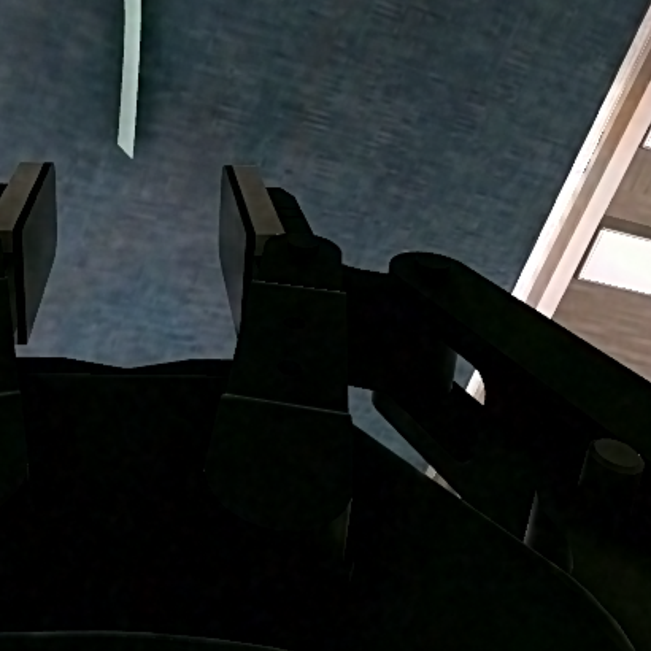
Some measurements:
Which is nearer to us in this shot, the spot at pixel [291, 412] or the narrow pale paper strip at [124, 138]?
That would be the spot at pixel [291, 412].
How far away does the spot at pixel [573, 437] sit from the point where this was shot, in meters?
Close to 0.094 m.
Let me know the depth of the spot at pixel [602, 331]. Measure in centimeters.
Maybe 144.7 cm.
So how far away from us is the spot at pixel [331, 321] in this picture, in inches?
Somewhere near 3.6 in.
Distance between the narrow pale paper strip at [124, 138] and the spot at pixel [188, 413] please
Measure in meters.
Straight line: 0.186 m.
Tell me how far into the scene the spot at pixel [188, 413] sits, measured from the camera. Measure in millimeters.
It's about 82 mm away.
